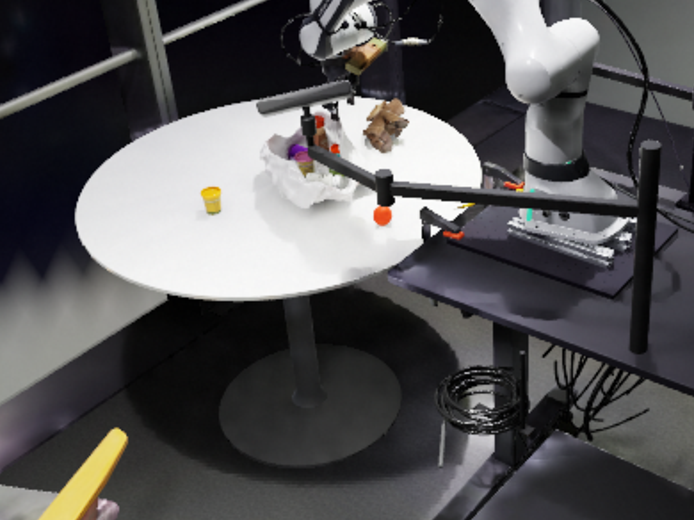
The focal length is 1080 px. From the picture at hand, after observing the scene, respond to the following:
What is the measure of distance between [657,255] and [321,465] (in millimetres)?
1157

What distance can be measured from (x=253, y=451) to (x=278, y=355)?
1.358 ft

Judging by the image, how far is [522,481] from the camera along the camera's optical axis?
2.020 metres

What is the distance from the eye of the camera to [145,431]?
3.069 meters

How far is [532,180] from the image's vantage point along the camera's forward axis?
2.128 meters

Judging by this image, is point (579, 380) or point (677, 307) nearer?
point (677, 307)

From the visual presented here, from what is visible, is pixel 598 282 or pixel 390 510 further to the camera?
pixel 390 510

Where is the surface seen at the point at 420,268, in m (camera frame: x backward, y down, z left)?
(-2.158, 0.016, -0.148)

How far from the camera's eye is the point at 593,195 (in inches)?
82.38

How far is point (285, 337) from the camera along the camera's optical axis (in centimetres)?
337.3

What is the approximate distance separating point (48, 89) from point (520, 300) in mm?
1487

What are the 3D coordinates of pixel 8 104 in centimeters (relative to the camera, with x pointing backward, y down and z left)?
(-279.4, -40.1, 87.1)

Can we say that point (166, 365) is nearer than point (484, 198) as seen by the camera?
No

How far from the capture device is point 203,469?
291.5cm

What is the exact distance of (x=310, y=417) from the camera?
3006mm

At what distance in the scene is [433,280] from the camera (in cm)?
211.7

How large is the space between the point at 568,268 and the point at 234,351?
4.910 ft
